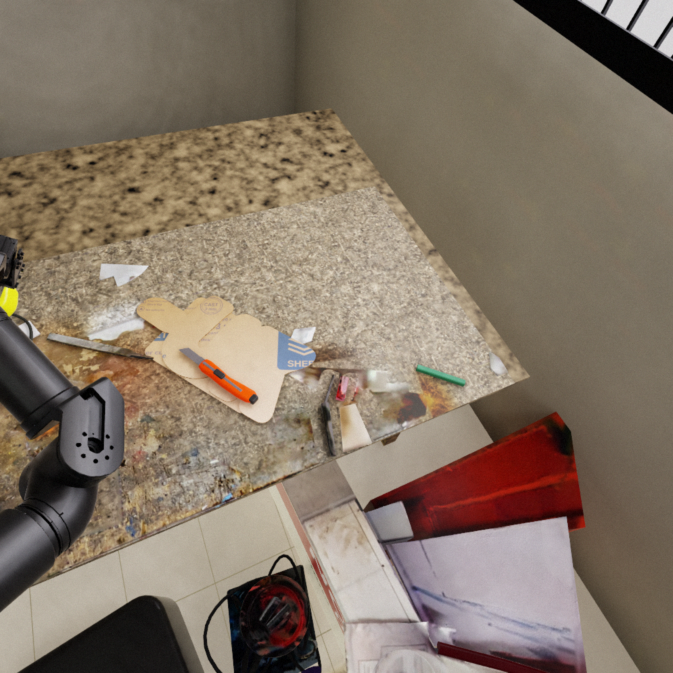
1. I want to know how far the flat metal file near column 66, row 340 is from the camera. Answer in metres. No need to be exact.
About 0.97 metres.
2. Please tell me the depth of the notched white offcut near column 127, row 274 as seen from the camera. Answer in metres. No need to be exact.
About 1.10 metres.
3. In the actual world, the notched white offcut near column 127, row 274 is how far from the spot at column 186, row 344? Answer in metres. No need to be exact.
About 0.28 metres.
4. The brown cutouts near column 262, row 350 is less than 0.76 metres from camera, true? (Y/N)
N.
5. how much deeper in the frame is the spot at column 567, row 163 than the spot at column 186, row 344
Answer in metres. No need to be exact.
About 0.24 metres.
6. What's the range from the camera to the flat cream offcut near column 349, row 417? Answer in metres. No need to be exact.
About 0.94 metres.
